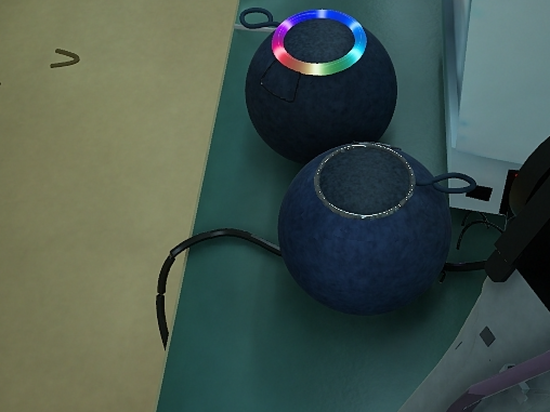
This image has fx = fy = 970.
(1) Check whether the distance from the camera to the black cable at x=160, y=317 is below 60 cm. Reply YES or NO.
Solution: NO
(2) Please compare the spot at pixel x=340, y=93 and the spot at pixel x=535, y=101 and say which is nearer to the camera.
Solution: Between the spot at pixel x=340, y=93 and the spot at pixel x=535, y=101, the one more in the foreground is the spot at pixel x=535, y=101.
(3) I want to know how far the spot at pixel x=362, y=98 is from the camera.
Solution: In this image, the depth of the spot at pixel x=362, y=98 is roughly 77.9 cm.
